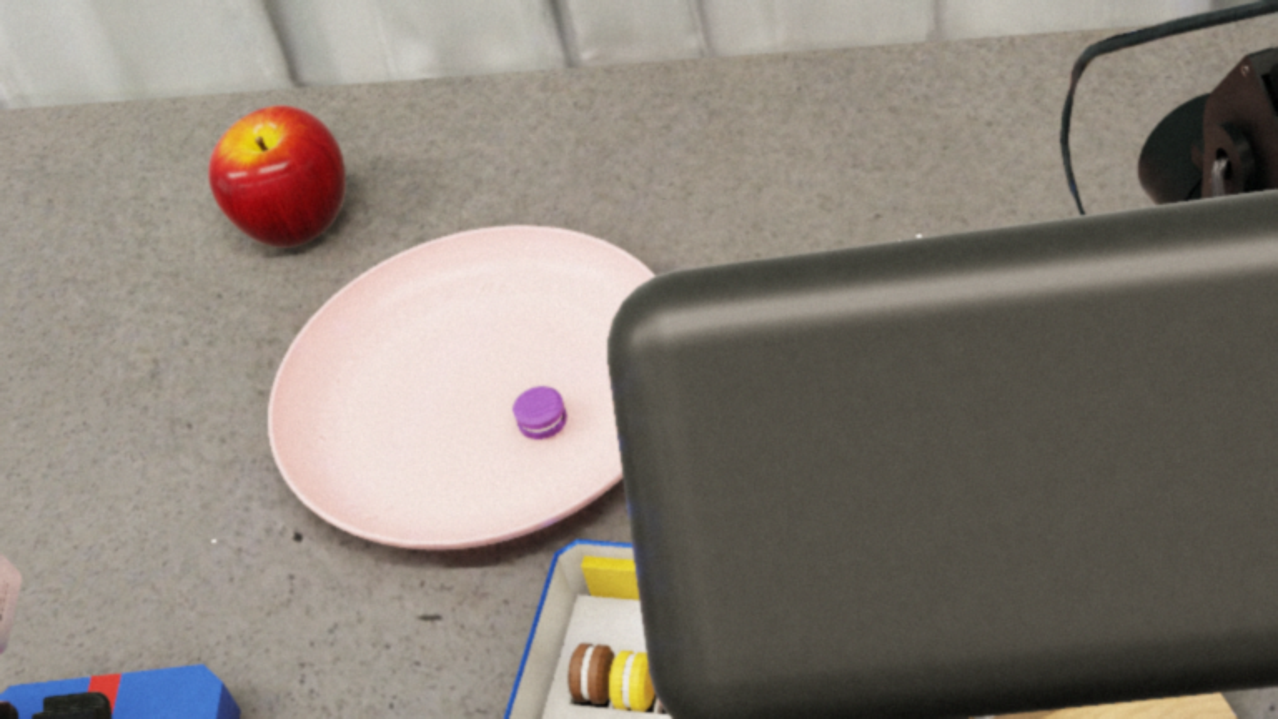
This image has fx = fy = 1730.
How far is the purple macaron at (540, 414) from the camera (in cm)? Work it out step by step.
Real size: about 3.0 cm
Opposite edges: (532, 387), (548, 437)
Size in the image = sqrt((548 - 532)^2 + (437 - 387)^2) = 52 px
Distance = focal length * real size / size in the image = 1730 * 3.0 / 52 = 99.8 cm
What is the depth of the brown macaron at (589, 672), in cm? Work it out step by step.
Real size: about 2.6 cm
Opposite edges: (585, 702), (594, 647)
Size in the image = sqrt((594 - 585)^2 + (702 - 647)^2) = 56 px
Distance = focal length * real size / size in the image = 1730 * 2.6 / 56 = 80.3 cm
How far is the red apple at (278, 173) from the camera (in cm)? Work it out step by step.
Real size: about 8.7 cm
Opposite edges: (231, 126), (331, 226)
Size in the image = sqrt((331 - 231)^2 + (226 - 126)^2) = 141 px
Distance = focal length * real size / size in the image = 1730 * 8.7 / 141 = 106.7 cm
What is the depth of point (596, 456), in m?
0.934
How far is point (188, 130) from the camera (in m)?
1.215
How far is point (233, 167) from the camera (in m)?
1.053
